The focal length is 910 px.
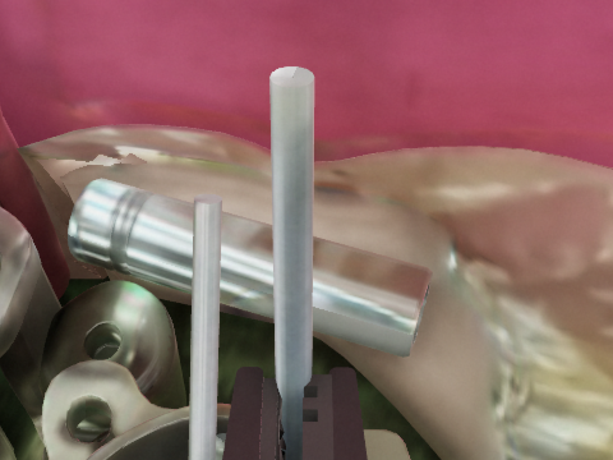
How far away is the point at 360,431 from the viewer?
0.391 ft

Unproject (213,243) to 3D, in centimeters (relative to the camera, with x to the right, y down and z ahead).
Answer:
(-1.5, 0.2, 15.2)

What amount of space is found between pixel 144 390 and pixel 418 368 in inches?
2.84

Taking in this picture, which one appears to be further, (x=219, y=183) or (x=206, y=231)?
(x=219, y=183)

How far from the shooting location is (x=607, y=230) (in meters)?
0.215

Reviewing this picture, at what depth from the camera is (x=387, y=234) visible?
0.261 metres

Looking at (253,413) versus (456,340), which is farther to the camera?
(456,340)

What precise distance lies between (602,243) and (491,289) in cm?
3.2

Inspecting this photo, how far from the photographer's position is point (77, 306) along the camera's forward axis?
0.245 meters

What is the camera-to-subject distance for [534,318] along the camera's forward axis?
8.83 inches

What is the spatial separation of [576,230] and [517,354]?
0.034 metres

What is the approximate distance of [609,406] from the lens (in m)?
0.216

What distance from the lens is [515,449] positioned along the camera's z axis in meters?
0.227

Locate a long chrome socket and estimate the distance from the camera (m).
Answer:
[121, 242], 0.239 m

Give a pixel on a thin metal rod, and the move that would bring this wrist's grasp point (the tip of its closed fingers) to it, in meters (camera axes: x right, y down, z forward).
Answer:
(286, 243), offset (-0.001, -0.024, -0.023)

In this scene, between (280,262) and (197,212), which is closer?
(280,262)

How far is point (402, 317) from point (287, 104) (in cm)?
13.4

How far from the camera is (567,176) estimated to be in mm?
224

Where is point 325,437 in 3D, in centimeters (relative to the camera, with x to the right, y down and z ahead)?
(0.2, 2.7, 11.8)
